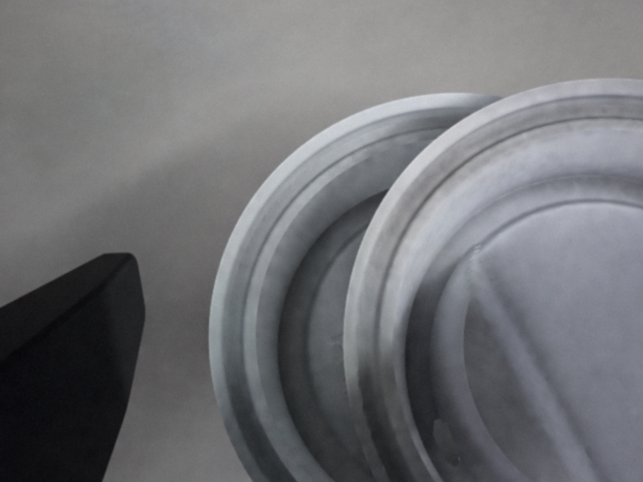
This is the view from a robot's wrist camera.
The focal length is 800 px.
Euclidean distance to the point at (242, 240) from fingertips - 0.049 m
the point at (583, 355) lateral offset from jaws - 0.029 m to the right
fingertips to the point at (430, 423) along approach axis - 0.010 m
the point at (583, 355) offset from the fingertips along pointing direction - 0.017 m
